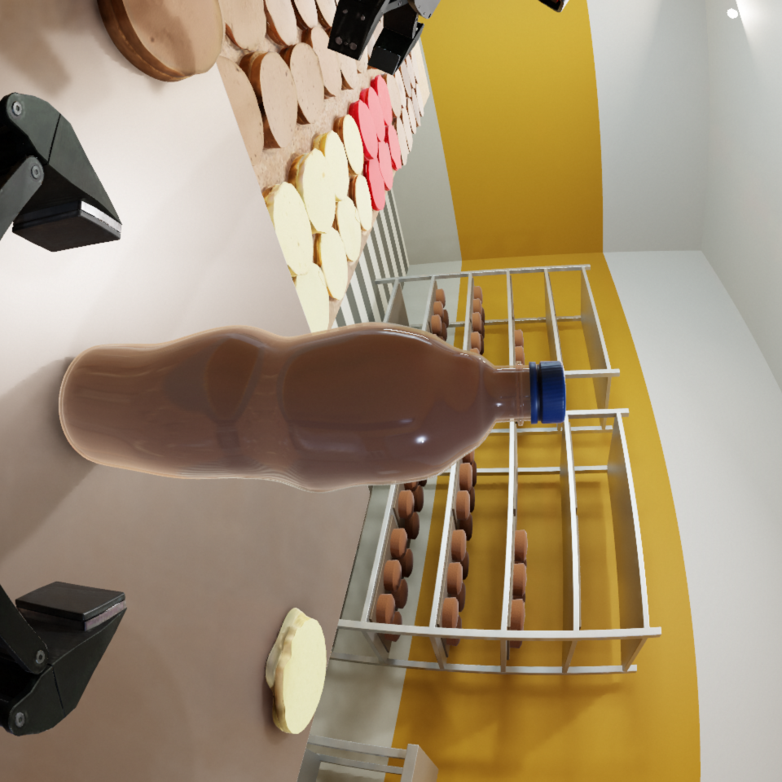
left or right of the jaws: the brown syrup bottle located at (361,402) right
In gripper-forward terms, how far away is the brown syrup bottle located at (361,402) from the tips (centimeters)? 5.6 cm
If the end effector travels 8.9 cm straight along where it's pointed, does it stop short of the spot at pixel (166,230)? yes
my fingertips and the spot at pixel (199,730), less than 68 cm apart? yes
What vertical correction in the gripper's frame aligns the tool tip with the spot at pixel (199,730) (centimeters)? down 28.1 cm
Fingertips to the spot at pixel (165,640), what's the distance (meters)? 0.284 m
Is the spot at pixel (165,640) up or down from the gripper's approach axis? down
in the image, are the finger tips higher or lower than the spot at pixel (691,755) higher
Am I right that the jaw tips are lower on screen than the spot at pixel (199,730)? no
